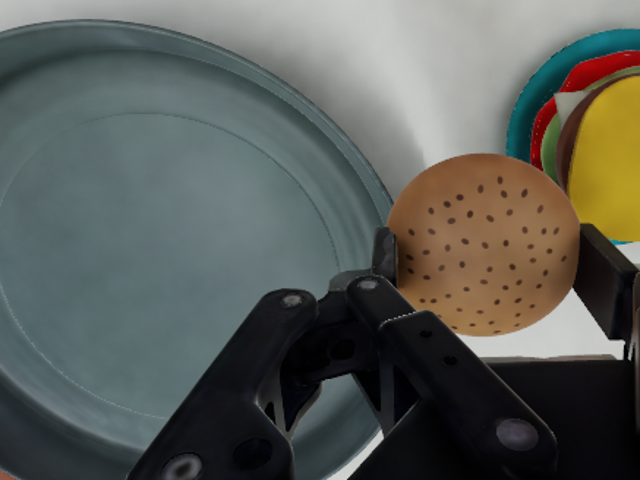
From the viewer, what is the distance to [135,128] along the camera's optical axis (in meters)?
0.235

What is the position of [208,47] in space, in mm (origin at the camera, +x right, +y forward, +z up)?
(-39, 185, 73)

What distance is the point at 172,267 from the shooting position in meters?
0.262

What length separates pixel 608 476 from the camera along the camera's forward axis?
6.9cm

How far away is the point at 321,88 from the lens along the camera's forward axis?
22.1 centimetres

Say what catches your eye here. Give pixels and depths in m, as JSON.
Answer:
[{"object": "toy burger cheese slice", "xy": [629, 136], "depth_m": 0.163}, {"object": "toy burger patty", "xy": [573, 126], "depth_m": 0.170}, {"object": "toy burger top bun", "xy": [492, 217], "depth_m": 0.138}]

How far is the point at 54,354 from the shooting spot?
29.5 cm

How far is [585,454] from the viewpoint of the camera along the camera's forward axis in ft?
0.241

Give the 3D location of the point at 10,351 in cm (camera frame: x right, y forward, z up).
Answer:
(-15.6, 29.8, -5.5)

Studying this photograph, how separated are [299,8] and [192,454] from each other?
185mm

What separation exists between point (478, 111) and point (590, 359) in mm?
148

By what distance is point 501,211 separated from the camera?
138 millimetres

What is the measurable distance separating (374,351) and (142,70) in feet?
0.548

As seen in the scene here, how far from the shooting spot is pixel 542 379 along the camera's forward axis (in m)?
0.089
